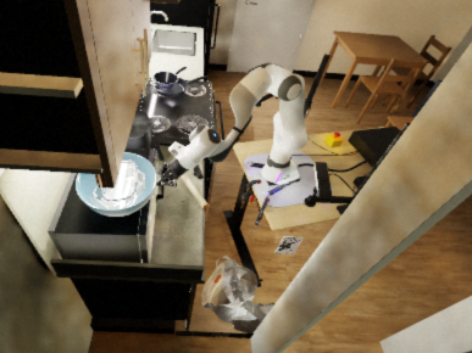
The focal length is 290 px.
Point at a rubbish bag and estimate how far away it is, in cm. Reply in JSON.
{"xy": [229, 285], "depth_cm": 171.9}
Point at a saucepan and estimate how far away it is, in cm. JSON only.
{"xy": [161, 80], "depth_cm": 219.8}
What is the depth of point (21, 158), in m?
0.753
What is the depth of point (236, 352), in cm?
181.3
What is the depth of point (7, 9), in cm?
52.5
